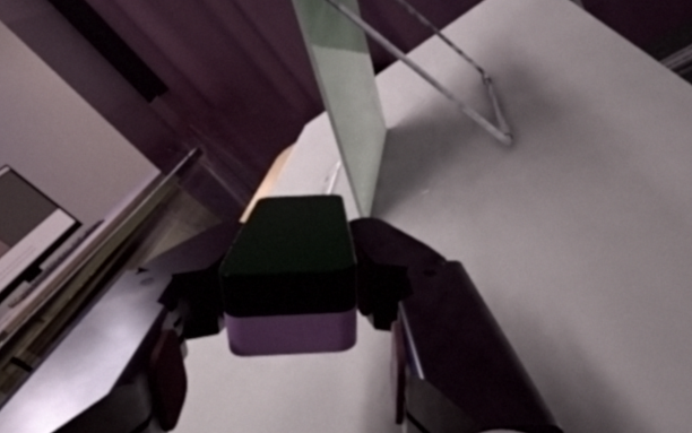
### How do the whiteboard eraser seen at (310, 250) and the spot at pixel (17, 0) compare, which is closer to the camera?
The whiteboard eraser seen at (310, 250).

### Work out how far the spot at pixel (327, 375) is from the camera's viewpoint. Roughly is fine. Say it as you would aloud.
Twenty-seven centimetres.

### How far from the camera would you say the spot at pixel (564, 284) is? Roughly is fine. Say it as you would aloud.
Twenty-one centimetres.

### Which one's further back, the spot at pixel (500, 347) or the spot at pixel (55, 282)?
The spot at pixel (55, 282).

### Please tell me whether the spot at pixel (124, 349) or the spot at pixel (348, 67) is farther from the camera.
The spot at pixel (348, 67).

### Next, the distance between the spot at pixel (348, 67) and the whiteboard eraser seen at (310, 250). Roughly is fine. Say it as you would aloud.
Twenty-nine centimetres.

### What is the direct line distance between the spot at pixel (327, 375) and the spot at pixel (17, 0)? Roughly is fine. Say it as you would aloud.
One hundred sixty-seven centimetres.

